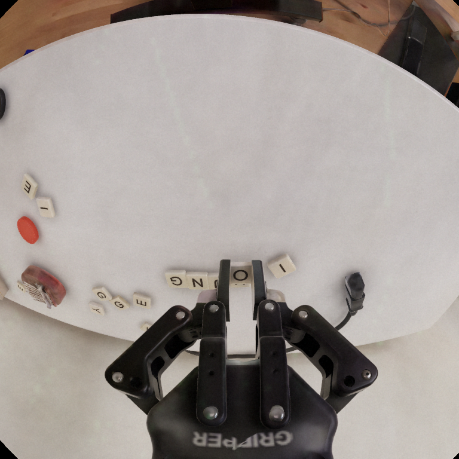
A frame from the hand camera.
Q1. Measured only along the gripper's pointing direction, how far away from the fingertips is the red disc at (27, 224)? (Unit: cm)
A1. 1.4 cm.

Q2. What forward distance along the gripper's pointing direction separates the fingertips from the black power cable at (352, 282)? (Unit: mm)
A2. 11 mm.

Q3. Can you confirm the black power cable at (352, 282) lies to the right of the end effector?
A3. Yes.

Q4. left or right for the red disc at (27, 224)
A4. Left.

